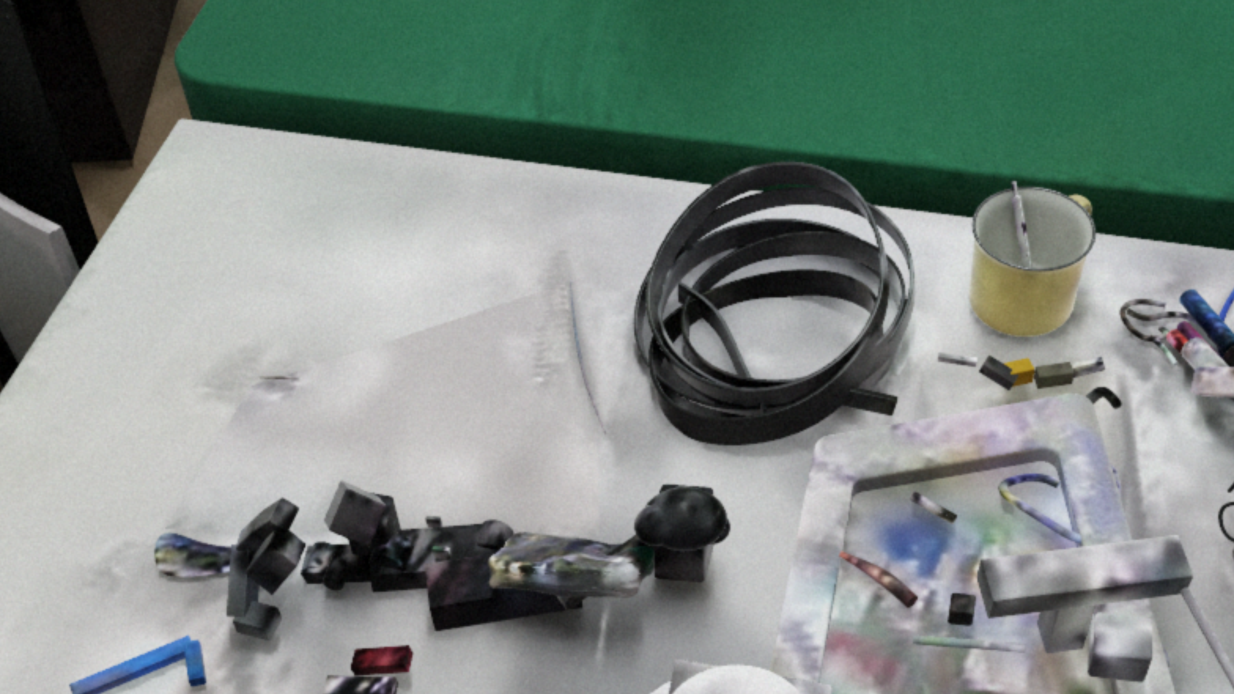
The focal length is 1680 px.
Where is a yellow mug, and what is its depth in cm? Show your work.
Pixel: (993, 288)
Edges: (1028, 336), (1035, 187)
Apparent span = √((1035 − 1028)² + (336 − 187)²) = 149 px
True span ≈ 12.1 cm
Distance from the camera = focal length × true span / apparent span = 1680 × 12.1 / 149 = 136.4 cm
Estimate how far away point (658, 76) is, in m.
1.590
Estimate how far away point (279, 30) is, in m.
1.669
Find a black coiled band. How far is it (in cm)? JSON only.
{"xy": [792, 241], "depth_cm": 144.6}
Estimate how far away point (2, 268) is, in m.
1.868
